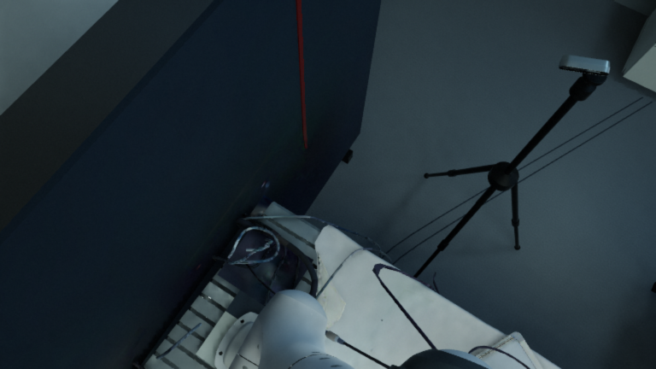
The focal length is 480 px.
Prompt: How do point column 556, row 272 and point column 233, row 266 compare, which is closer to the camera?
Response: point column 233, row 266

Prompt: How do point column 270, row 73 and point column 453, row 287 compare, which is closer to the camera?
Response: point column 270, row 73

Prompt: How do point column 163, row 353 and point column 449, row 110 compare, which is closer to the camera?
Response: point column 163, row 353

Prompt: In this picture, how far from the camera is point column 535, row 174? Report lengths in feet.
Response: about 6.8 feet

